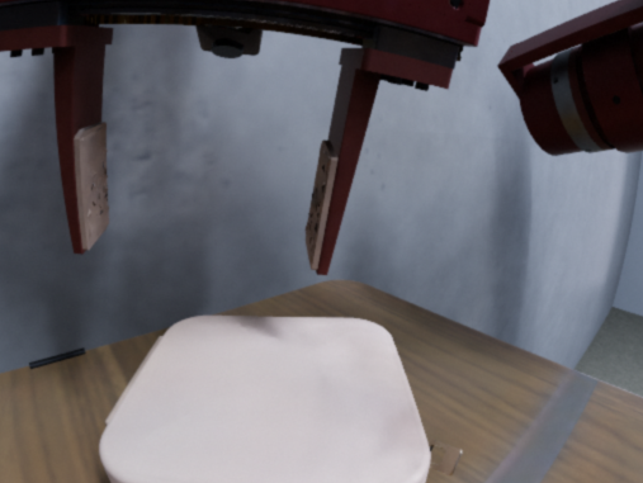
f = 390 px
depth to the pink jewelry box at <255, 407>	110 mm
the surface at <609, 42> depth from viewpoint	153 mm
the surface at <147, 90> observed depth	215 mm
